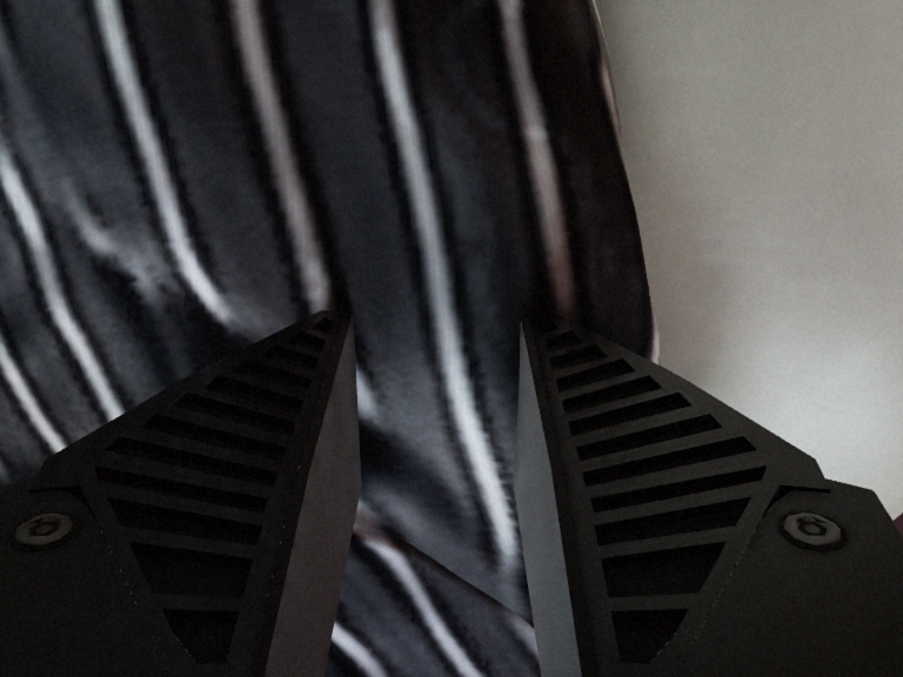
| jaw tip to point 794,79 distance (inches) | 3.2 |
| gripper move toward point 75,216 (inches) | 1.9 left / 1.0 up / 0.3 forward |
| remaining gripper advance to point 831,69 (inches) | 1.6 |
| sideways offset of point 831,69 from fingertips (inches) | 2.5 right |
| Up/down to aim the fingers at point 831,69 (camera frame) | up |
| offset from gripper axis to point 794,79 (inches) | 2.2 right / 1.4 up |
